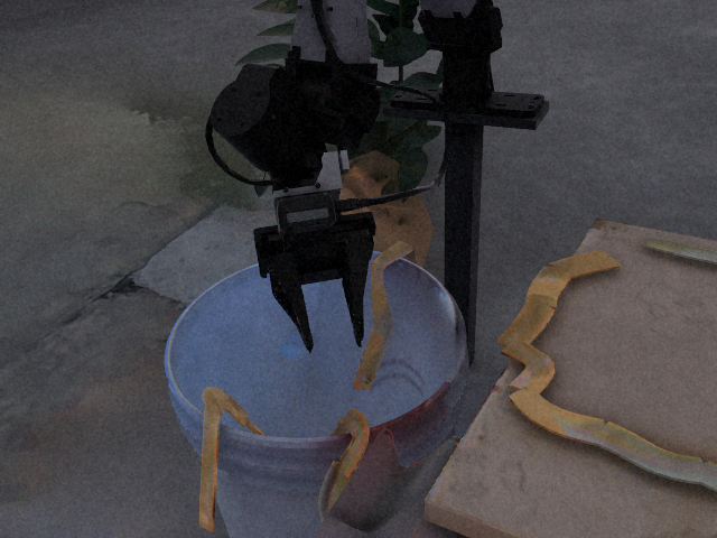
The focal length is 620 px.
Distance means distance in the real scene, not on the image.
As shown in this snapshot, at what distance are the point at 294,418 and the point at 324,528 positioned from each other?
1.779 feet

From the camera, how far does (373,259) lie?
0.74 m

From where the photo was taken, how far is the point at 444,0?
71.0cm

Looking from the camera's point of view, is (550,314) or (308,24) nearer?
(550,314)

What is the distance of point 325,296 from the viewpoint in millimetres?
787

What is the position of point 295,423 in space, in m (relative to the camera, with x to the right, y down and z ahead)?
(-0.088, 0.215, 0.868)

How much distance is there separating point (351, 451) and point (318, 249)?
0.16m

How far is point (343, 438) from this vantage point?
49.9 cm

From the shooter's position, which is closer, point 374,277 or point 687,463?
point 687,463

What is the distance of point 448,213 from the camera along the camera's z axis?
0.92 m

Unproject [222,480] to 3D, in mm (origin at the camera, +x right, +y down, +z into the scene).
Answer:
(-130, 202, 594)

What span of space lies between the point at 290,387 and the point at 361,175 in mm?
635

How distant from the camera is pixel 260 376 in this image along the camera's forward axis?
800 mm

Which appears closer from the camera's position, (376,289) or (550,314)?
(550,314)

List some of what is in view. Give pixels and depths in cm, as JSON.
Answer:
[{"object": "long winding strip", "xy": [669, 462], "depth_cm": 32.9}]

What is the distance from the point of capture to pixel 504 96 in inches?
32.80

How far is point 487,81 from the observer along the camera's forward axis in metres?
0.82

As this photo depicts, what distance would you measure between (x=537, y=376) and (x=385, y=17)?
164.1cm
